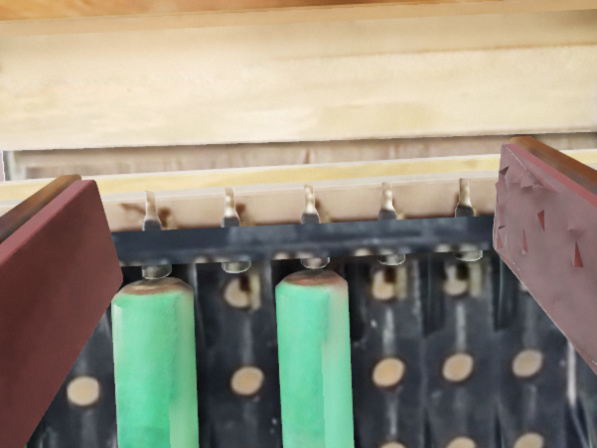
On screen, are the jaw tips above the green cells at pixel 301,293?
Yes.
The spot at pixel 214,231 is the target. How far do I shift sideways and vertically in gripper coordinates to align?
Move 2.1 centimeters left and 1.6 centimeters down.
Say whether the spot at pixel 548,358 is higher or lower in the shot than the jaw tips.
In the shot, the spot at pixel 548,358 appears lower than the jaw tips.
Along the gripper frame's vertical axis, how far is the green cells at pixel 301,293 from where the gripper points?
Around 3.1 centimeters down, I think.
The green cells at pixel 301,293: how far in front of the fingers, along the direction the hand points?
Around 1.8 centimeters to go.
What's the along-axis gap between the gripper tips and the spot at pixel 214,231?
Looks like 2.3 centimeters.
